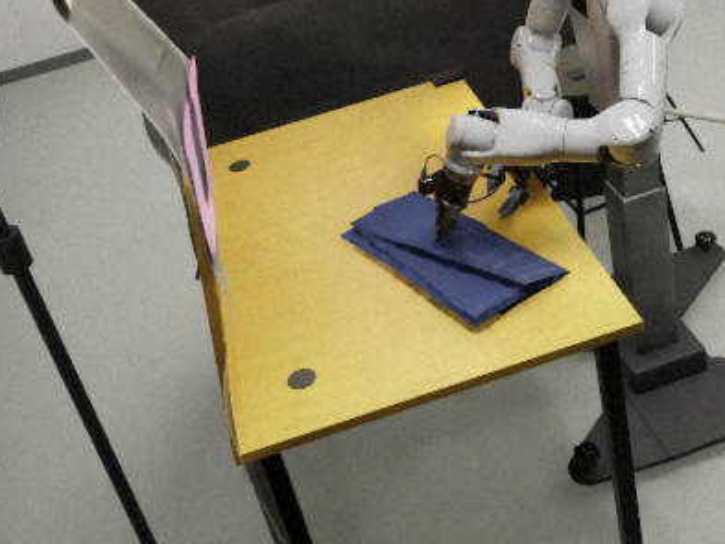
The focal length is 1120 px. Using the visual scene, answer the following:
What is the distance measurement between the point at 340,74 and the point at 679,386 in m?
1.36

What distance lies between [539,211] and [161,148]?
1.14 meters

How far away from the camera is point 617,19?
218.1 centimetres

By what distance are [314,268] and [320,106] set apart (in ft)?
3.50

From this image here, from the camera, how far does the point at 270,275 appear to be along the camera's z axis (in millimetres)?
2517

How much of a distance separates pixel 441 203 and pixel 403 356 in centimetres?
32.7

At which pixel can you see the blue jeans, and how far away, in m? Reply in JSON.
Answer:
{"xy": [478, 270], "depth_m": 2.319}

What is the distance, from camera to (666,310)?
286.3cm

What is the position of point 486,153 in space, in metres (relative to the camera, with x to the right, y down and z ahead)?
(0.243, -0.232, 2.180)

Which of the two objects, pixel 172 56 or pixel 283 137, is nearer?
pixel 172 56

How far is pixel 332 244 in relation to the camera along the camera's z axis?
8.406 ft

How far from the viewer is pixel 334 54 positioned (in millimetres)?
3388

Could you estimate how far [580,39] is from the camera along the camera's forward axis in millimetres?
2472

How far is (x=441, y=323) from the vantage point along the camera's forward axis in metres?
2.26

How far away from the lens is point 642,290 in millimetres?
2805

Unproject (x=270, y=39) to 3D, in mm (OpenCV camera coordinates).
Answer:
(-278, -700, 3332)

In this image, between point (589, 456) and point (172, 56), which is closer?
point (172, 56)

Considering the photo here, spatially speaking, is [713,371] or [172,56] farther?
[713,371]
